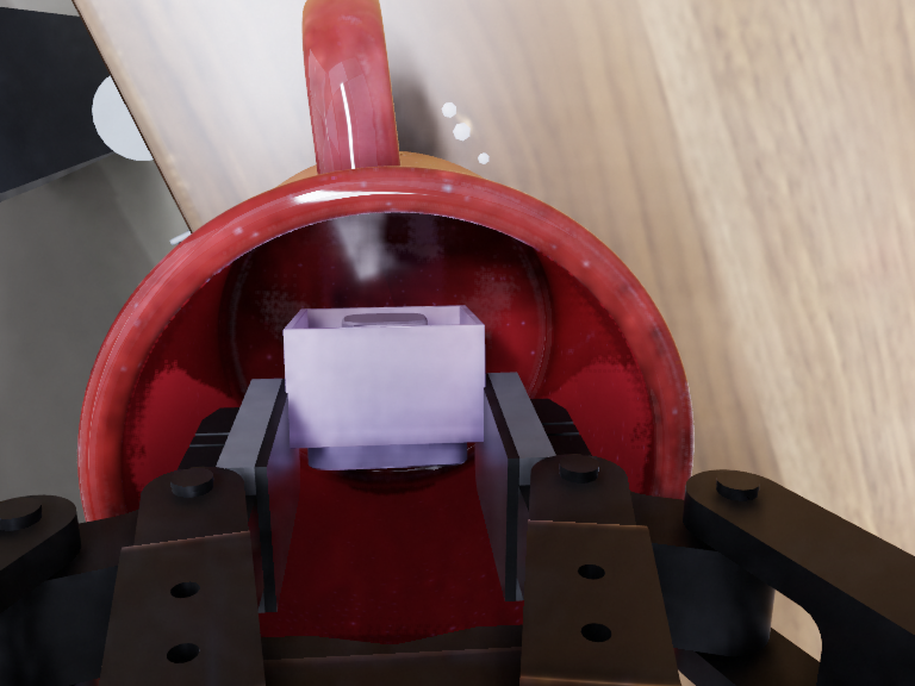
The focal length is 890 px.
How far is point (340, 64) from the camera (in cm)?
12.9
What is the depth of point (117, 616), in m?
0.074
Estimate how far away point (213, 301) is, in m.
0.185
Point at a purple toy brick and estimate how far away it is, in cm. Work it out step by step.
Location: (347, 378)
Edges: (286, 390), (484, 385)
Apparent size = sqrt((484 - 286)**2 + (390 - 385)**2) = 198 px
Actual size ~ 3.2 cm
Distance = focal length * actual size / apparent size = 890 * 3.2 / 198 = 14.4 cm
